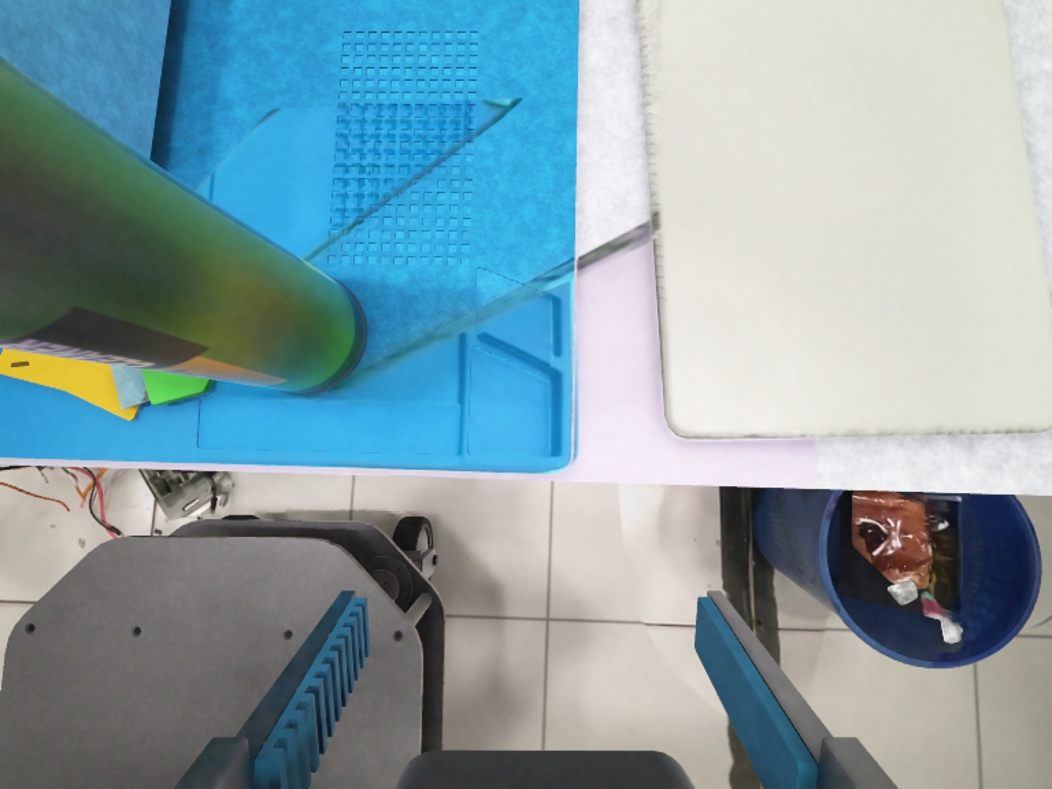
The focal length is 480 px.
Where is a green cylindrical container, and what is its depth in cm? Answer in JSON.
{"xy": [113, 223], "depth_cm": 10.3}
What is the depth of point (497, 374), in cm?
22.9
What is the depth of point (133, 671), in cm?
60.9
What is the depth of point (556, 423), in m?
0.225
